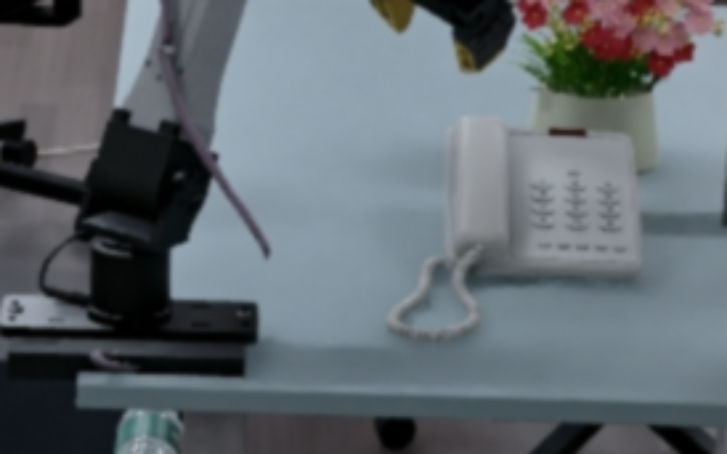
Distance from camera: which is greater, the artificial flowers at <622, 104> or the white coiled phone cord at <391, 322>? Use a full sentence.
Between the white coiled phone cord at <391, 322> and the artificial flowers at <622, 104>, the one that lies farther from the camera is the artificial flowers.
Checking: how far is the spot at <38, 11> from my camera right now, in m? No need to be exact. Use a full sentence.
The range from the camera to the spot at <38, 11> is 4.7 m.
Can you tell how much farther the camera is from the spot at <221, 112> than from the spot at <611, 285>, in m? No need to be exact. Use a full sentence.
The spot at <221, 112> is more remote from the camera than the spot at <611, 285> by 0.4 m.
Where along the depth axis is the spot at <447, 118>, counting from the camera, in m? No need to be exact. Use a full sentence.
The spot at <447, 118> sits 3.0 m from the camera.
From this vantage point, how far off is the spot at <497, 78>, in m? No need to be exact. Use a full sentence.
The spot at <497, 78> lies at roughly 3.2 m from the camera.
